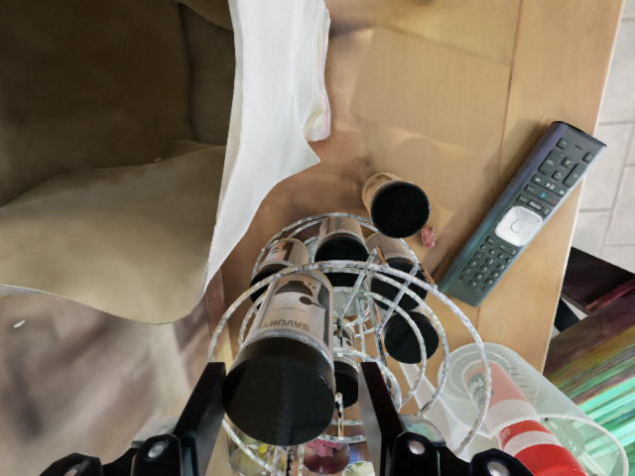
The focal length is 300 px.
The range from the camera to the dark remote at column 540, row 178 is twenty-eight centimetres.
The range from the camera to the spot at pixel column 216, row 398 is eleven centimetres.
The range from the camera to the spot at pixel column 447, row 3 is twenty-seven centimetres.
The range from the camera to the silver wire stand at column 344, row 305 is twenty-one centimetres.
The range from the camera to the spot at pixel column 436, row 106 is twenty-nine centimetres.
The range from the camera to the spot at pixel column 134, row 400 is twenty-two centimetres.
